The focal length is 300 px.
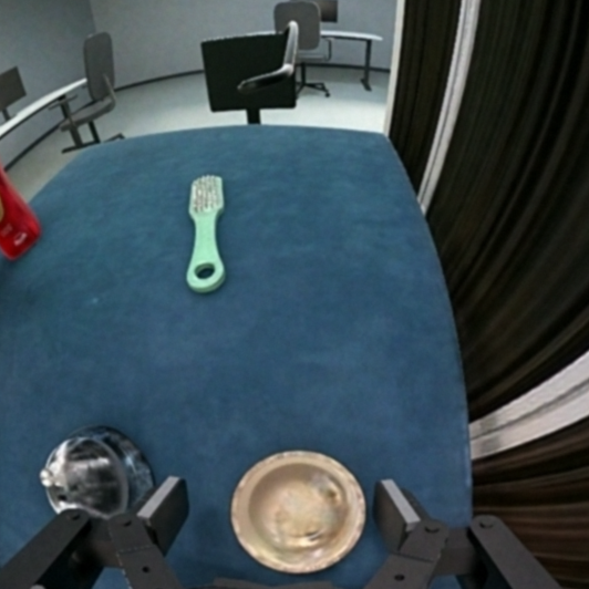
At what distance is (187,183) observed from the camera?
0.325 metres

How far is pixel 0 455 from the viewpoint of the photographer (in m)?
0.128

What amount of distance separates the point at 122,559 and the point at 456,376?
206 millimetres

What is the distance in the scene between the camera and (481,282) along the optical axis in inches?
16.28

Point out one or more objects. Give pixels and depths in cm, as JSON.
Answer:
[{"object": "green foot file brush", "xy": [213, 207], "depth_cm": 27.9}]

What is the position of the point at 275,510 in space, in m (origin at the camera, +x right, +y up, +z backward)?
(-0.010, -0.114, -0.127)

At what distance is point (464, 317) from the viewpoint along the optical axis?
1.528 ft

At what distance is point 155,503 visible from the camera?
0.083 m

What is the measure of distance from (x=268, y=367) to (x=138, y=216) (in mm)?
229

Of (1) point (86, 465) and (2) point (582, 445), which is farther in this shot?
(2) point (582, 445)

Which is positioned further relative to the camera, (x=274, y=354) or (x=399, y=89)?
(x=399, y=89)

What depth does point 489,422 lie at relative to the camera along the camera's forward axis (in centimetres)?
33.2

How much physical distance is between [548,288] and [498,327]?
0.378 ft

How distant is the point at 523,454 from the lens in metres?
0.260

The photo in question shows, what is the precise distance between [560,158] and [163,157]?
52.3 cm

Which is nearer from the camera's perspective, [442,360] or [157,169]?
[442,360]

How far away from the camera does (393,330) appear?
202 mm

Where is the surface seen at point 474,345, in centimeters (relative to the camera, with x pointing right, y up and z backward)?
(29.7, -8.6, -42.2)
